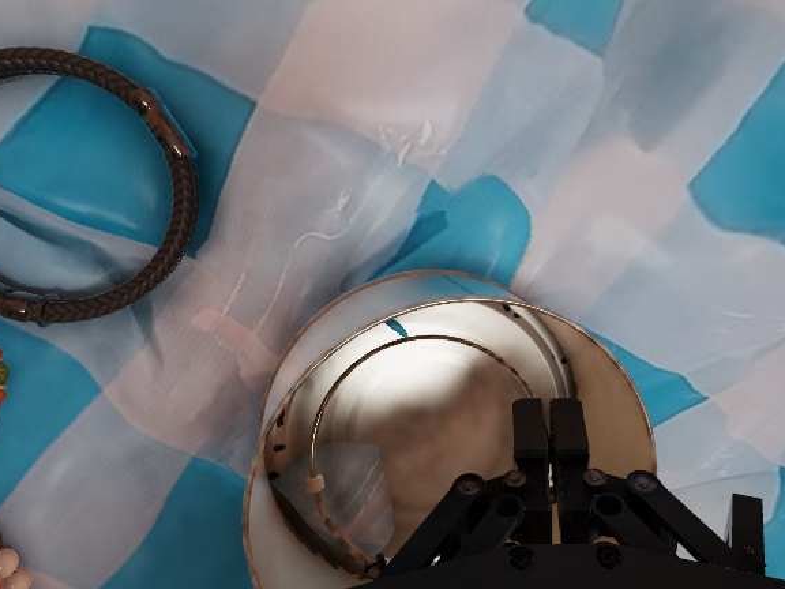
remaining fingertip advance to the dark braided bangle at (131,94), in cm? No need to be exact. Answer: The dark braided bangle at (131,94) is 5 cm ahead.
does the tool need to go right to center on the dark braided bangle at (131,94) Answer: No
